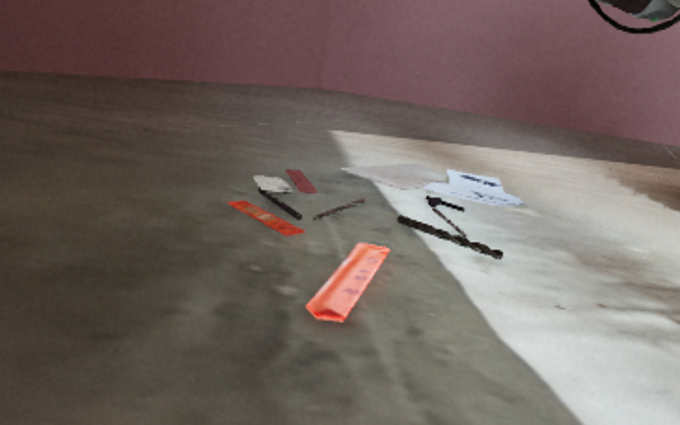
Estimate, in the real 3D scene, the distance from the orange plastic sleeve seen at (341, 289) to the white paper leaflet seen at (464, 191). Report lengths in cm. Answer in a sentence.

Measured in 3D, the distance from the orange plastic sleeve seen at (341, 289) to the white paper leaflet seen at (464, 191) is 40.2 cm.

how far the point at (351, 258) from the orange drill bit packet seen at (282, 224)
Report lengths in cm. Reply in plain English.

Straight-line distance, the point at (351, 258) to the orange drill bit packet seen at (282, 224): 9.7 cm.

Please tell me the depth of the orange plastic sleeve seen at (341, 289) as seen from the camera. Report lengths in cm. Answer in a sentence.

In camera coordinates, the orange plastic sleeve seen at (341, 289) has a depth of 33.1 cm.

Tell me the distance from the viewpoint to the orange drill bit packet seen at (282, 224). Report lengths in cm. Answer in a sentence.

The orange drill bit packet seen at (282, 224) sits 44.7 cm from the camera.

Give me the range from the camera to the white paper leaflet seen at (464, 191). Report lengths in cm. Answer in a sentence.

As far as I can tell, the white paper leaflet seen at (464, 191) is 67.7 cm from the camera.

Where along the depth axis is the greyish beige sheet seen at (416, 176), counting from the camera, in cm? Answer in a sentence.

The greyish beige sheet seen at (416, 176) lies at roughly 74.3 cm from the camera.

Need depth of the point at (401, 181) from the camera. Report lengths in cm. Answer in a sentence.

The depth of the point at (401, 181) is 69.1 cm.

